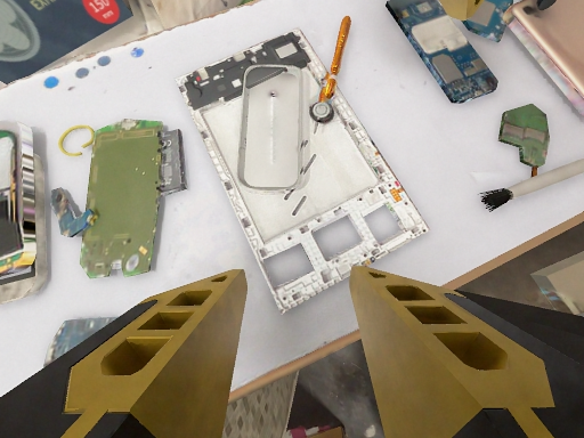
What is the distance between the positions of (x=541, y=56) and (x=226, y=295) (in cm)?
31.6

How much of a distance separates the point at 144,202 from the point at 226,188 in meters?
0.062

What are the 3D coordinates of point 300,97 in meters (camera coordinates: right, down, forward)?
(0.007, -0.104, 0.170)

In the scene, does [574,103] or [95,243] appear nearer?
[95,243]

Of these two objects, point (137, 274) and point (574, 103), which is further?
point (574, 103)

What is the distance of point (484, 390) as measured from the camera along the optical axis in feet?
0.108

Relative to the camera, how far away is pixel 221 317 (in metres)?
0.067

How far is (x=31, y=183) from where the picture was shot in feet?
0.489

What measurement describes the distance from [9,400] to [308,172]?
155 mm

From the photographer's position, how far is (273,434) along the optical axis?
0.396m

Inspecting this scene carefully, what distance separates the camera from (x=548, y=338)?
0.270 metres

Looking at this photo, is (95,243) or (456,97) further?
(456,97)

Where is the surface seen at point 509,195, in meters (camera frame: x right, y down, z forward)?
(0.165, -0.018, 0.150)

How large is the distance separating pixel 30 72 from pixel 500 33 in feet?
2.981

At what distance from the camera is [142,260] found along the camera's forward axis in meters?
0.142

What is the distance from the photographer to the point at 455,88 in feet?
0.564

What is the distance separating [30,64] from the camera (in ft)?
1.553
